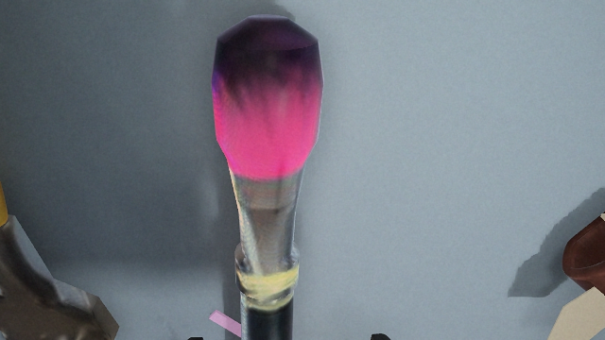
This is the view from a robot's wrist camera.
- the pink strip @ (x=231, y=322) camera distance: 0.14 m
- the black handled brush @ (x=285, y=83) camera depth: 0.09 m
- the spot at pixel (x=148, y=113) range from camera: 0.12 m
- dist the pink strip @ (x=231, y=322) to the black handled brush @ (x=285, y=83): 0.08 m
- the spot at pixel (x=199, y=84) z-depth: 0.11 m
- distance camera to the spot at pixel (x=428, y=295): 0.14 m
- the spot at pixel (x=273, y=306) depth from viewpoint: 0.12 m
- estimated depth of the spot at pixel (x=285, y=297): 0.12 m
